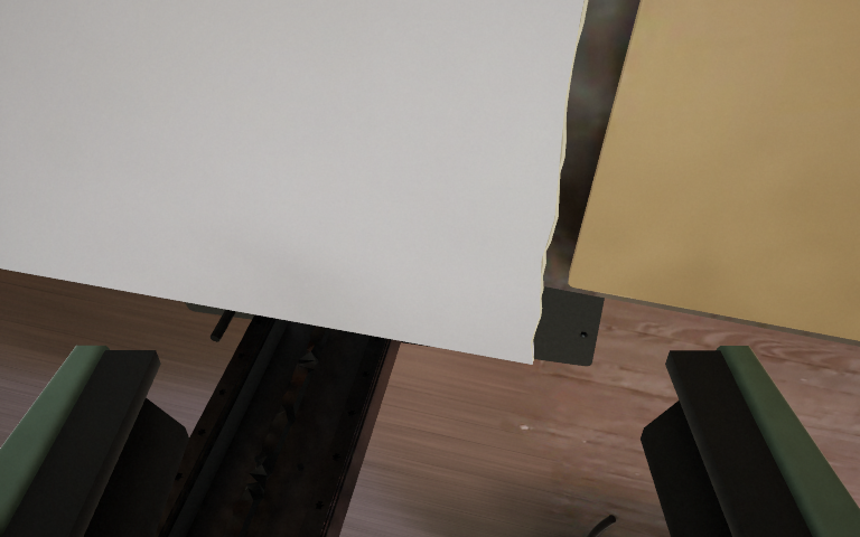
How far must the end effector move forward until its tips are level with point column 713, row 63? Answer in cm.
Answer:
0.8 centimetres
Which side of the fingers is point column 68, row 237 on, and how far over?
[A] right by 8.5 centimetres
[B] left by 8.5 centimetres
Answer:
B
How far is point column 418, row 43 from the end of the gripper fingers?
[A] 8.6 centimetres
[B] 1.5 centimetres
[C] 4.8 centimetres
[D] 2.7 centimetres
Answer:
C
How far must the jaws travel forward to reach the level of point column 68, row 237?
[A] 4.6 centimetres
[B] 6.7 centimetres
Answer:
A
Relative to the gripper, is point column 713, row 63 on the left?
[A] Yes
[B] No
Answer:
B
